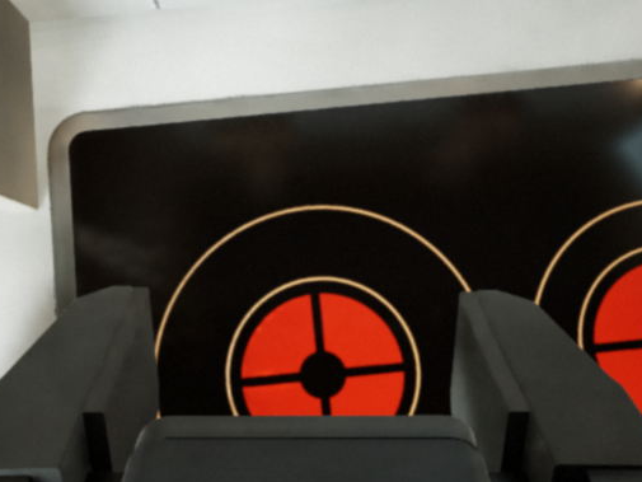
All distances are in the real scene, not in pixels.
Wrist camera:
As the crow flies, the spot at <34, 29> to the spot at <535, 9> is 17.1 centimeters.
The camera is separated from the spot at <397, 328> by 24.4 centimeters.
In this image, the depth of the spot at <379, 70> is roughly 25.7 centimeters.
The spot at <37, 197> is at a depth of 24.9 centimeters.
distance from the spot at <397, 328> to the spot at <37, 197> is roughly 12.5 centimeters
Along the camera's viewing axis, the spot at <244, 242> is 24.6 centimeters out.
Looking through the camera, the spot at <106, 209> is about 24.7 centimeters away.
The z-distance from the camera to the spot at <535, 9> is 26.1 centimeters.
